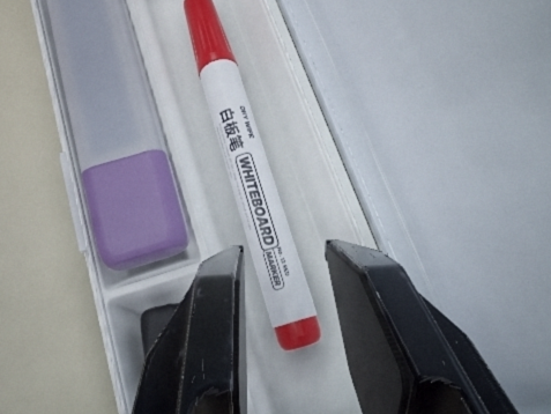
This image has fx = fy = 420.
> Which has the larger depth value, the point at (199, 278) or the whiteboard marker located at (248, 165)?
the whiteboard marker located at (248, 165)
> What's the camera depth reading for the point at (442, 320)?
3.0 inches
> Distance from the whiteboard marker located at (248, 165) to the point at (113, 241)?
1.9 inches
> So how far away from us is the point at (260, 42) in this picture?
6.5 inches
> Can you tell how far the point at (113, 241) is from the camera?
4.7 inches
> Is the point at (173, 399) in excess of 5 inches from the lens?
no
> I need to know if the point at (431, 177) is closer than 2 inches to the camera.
no
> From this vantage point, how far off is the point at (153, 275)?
5.0 inches
